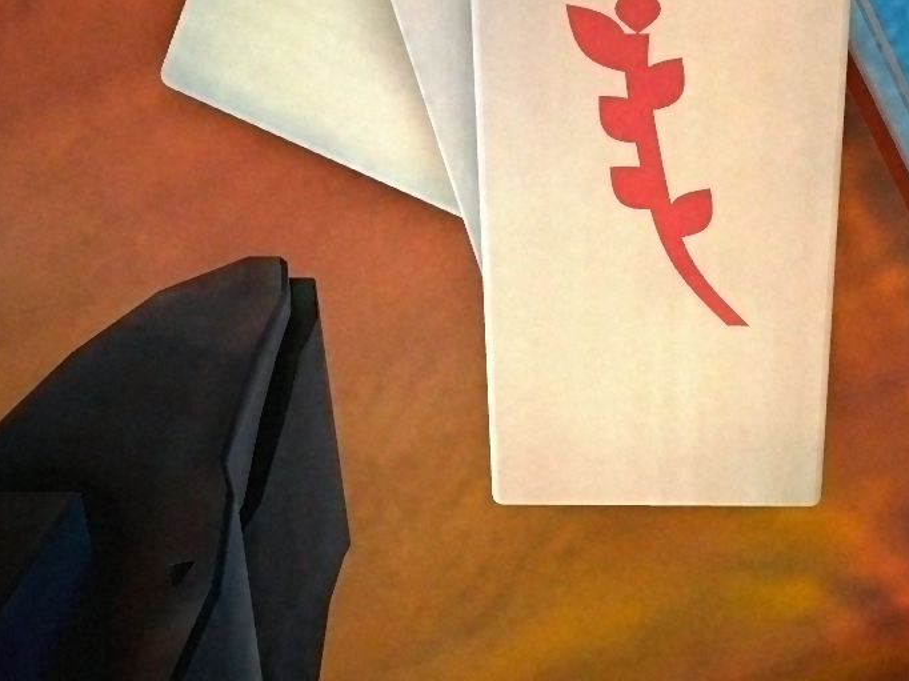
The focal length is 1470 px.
1. Estimate how far the point at (615, 232) sits to the left or right of the gripper tips.
left 0.6 cm
2. How far is the rectangular block at (656, 32) from my fingertips?
3.0 cm
3. Work out how far the gripper fingertips are from the point at (784, 309).
1.6 cm
4. How far ahead, along the approach direction, is the point at (615, 232) from the gripper fingers?
1.3 cm
